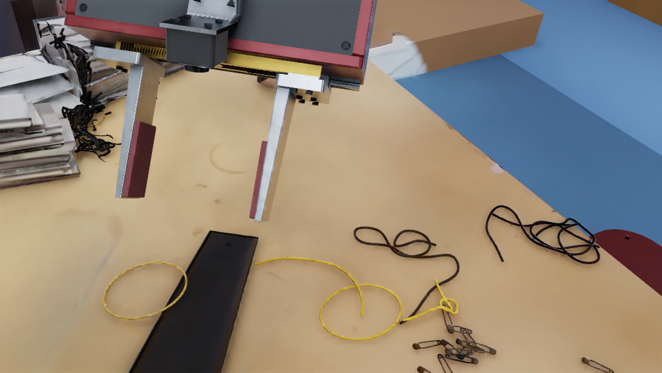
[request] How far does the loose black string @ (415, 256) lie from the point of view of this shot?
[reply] Around 39.6 centimeters.
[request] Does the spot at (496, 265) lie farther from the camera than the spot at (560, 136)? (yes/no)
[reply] No
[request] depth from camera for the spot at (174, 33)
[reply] Maybe 26.5 centimeters.
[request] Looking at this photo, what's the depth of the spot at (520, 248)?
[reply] Estimated at 41.2 centimeters.
